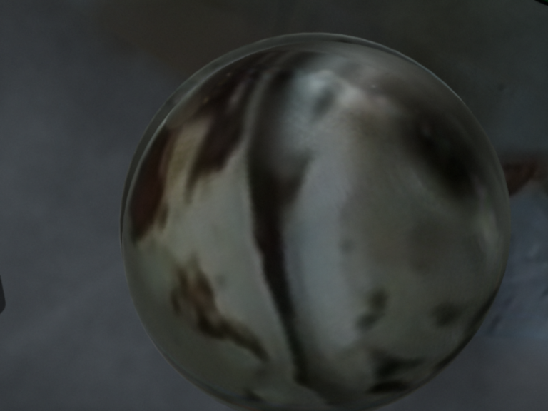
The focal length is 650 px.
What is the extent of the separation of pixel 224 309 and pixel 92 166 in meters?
0.150

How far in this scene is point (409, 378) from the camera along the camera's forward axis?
0.126 meters

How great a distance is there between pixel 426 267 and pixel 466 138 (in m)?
0.028

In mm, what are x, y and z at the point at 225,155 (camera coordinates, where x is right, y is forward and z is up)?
(-9, 117, 9)

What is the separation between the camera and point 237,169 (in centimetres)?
11.5

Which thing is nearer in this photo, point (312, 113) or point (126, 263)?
point (312, 113)

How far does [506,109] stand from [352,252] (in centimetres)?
16.1

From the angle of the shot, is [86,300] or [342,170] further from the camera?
[86,300]

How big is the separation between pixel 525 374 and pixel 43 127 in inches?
8.22

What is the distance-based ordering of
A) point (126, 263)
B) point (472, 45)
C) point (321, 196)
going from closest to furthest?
point (321, 196), point (126, 263), point (472, 45)

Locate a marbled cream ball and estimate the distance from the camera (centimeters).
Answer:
(245,244), 11.3 centimeters

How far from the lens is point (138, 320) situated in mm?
254

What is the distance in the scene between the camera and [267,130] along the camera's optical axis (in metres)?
0.116

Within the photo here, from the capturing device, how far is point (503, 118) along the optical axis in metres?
0.246

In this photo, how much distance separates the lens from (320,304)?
0.112m

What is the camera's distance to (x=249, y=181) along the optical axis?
0.114 m

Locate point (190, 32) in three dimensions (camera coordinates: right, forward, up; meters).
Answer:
(-0.031, 0.244, 0.065)

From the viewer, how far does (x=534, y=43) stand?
0.800 feet
